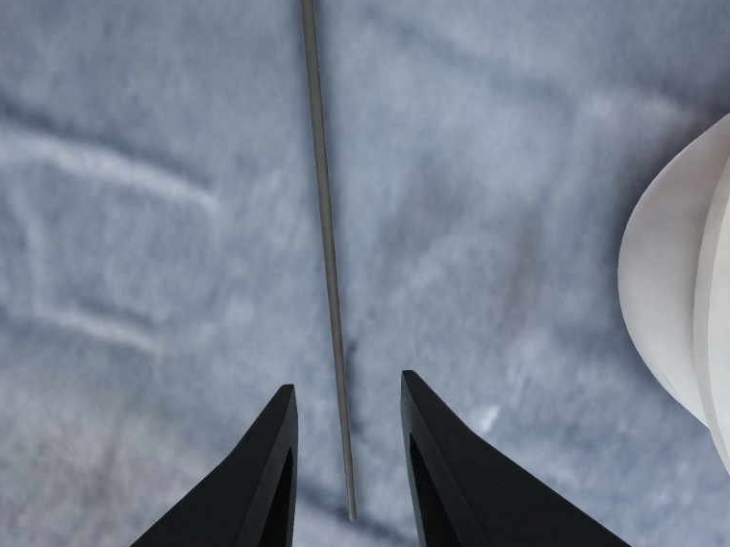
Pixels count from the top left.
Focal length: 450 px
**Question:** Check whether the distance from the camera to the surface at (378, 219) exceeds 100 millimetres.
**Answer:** yes

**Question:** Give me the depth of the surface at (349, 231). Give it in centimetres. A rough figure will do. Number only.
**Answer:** 21

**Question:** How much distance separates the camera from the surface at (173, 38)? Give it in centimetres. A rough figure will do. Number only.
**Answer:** 20

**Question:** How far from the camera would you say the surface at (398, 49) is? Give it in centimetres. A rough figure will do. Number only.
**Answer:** 20

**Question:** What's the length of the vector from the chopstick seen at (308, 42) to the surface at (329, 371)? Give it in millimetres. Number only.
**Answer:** 145

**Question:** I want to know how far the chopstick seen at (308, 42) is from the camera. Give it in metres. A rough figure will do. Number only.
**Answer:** 0.19

